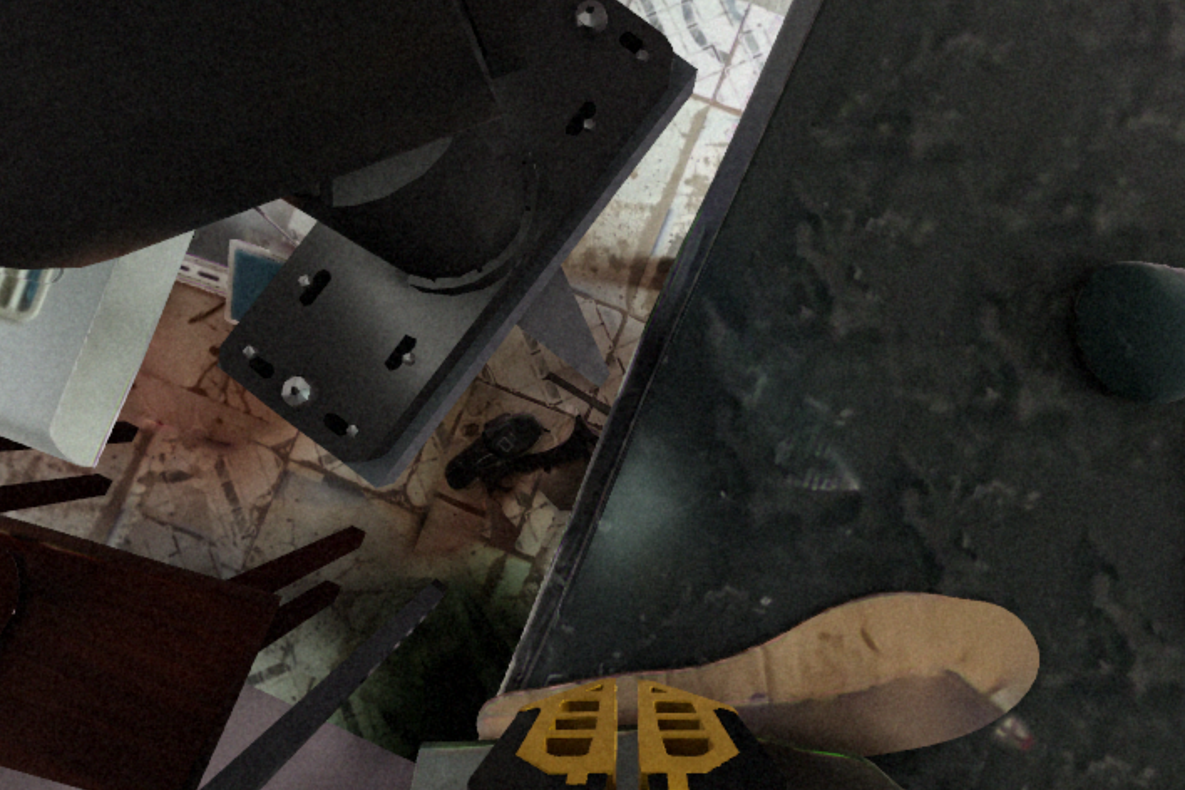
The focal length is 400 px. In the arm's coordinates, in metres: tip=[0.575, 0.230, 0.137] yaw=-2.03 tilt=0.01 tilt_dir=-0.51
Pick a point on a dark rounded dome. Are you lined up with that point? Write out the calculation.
Dark rounded dome: pixel (1150, 333)
Going straight down, the gripper lands at: (626, 630)
Offset right in the picture ≈ 0.209 m
Offset up in the picture ≈ 0.127 m
Picture right, in the arm's axes = (cos(yaw), sin(yaw)) = (cos(-2.03), sin(-2.03)) = (-0.443, -0.896)
Picture up, in the arm's axes = (-sin(yaw), cos(yaw)) = (0.896, -0.443)
Move = offset right × picture right + offset up × picture up = 0.209 × (-0.443, -0.896) + 0.127 × (0.896, -0.443) = (0.021, -0.244) m
New position = tip + move = (0.575, 0.230) + (0.021, -0.244) = (0.596, -0.014) m
Distance to move = √(0.021² + (-0.244)²) = 0.245 m
Lined up (within 0.02 m)? 0.245 ≥ 0.02, so no
